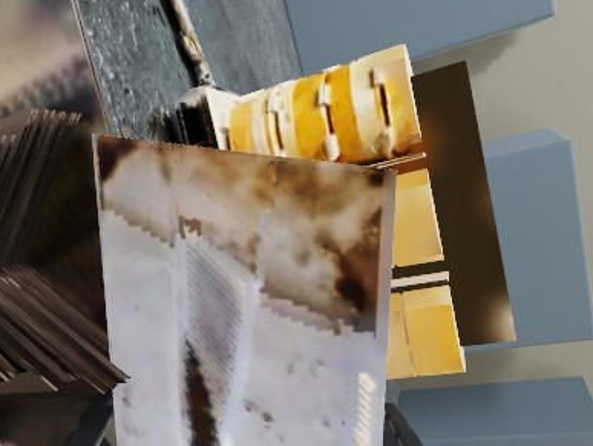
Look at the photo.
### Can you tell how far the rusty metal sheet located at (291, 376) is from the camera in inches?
5.6 inches.

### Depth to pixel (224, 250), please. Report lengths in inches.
5.6 inches.

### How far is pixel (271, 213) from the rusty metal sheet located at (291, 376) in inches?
1.7 inches.

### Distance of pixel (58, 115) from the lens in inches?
6.1 inches.

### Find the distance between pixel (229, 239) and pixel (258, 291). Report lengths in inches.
0.6 inches.

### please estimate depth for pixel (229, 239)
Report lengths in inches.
5.6 inches.

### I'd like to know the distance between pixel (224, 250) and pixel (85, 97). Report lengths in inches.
2.6 inches.

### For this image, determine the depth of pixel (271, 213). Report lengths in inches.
5.4 inches.

